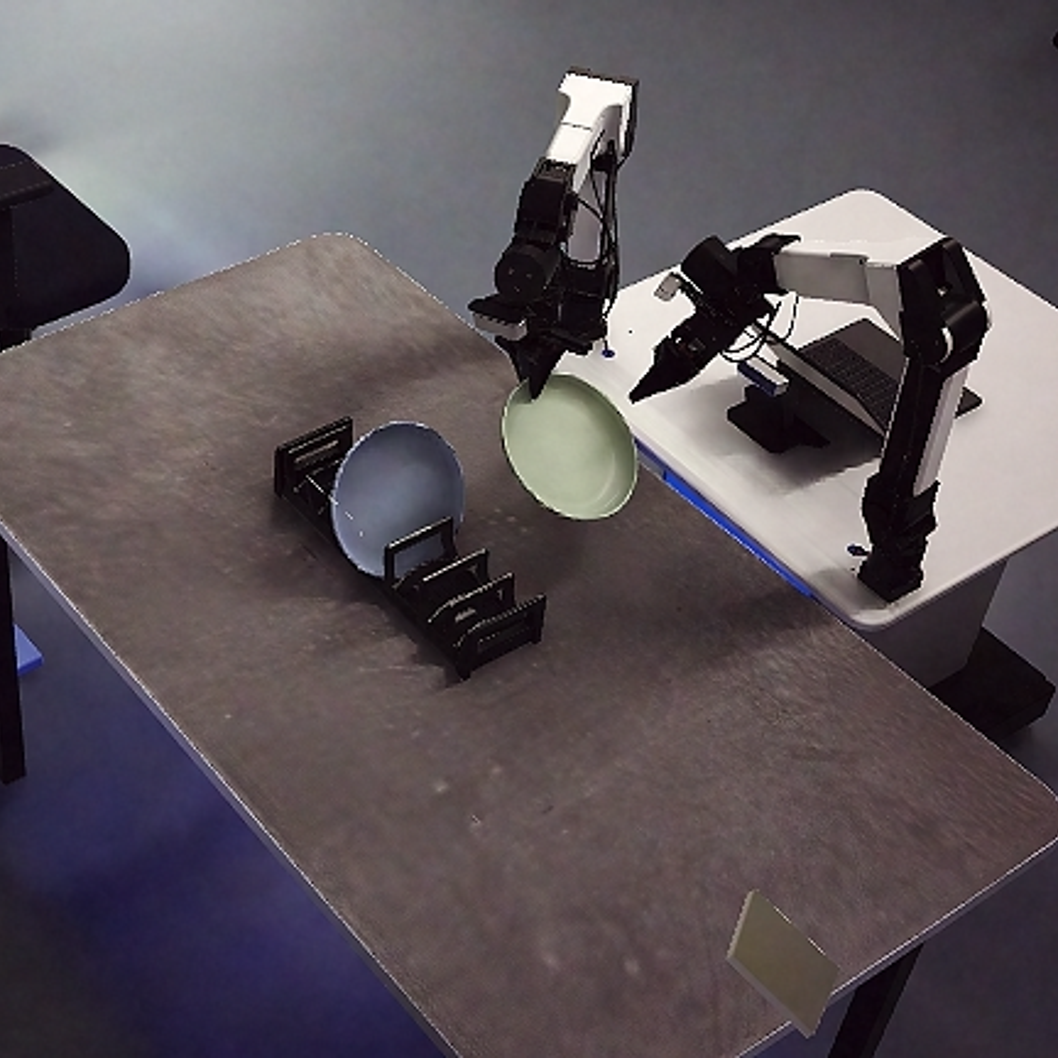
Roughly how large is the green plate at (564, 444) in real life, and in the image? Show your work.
True span ≈ 19.6 cm
Opposite edges: (512, 389), (624, 501)
Span in pixels = √((624 - 512)² + (501 - 389)²) = 158 px
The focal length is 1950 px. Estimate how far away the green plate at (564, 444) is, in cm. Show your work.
Depth = focal length · true span / span in pixels = 1950 · 19.6 / 158 = 241.9 cm
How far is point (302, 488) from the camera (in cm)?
250.4
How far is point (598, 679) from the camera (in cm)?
230.7
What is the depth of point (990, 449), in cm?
262.5
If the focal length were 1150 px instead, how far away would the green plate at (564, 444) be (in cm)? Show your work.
Depth = focal length · true span / span in pixels = 1150 · 19.6 / 158 = 142.7 cm
